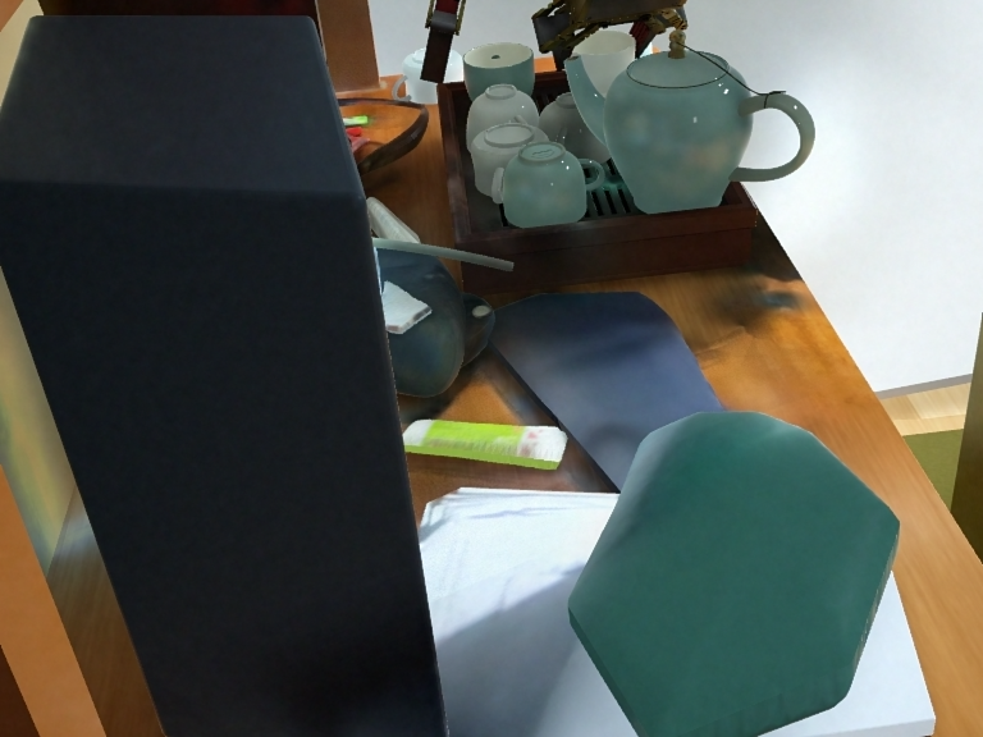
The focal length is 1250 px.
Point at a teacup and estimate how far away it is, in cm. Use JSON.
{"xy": [559, 192], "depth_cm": 91.0}
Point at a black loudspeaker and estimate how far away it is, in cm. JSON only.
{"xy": [238, 436], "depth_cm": 48.1}
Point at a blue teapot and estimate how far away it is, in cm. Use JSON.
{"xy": [693, 164], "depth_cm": 87.6}
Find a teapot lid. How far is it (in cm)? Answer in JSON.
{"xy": [679, 65], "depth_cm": 87.4}
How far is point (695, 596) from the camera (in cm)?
58.0
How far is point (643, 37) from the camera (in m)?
1.083
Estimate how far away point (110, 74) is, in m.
0.525
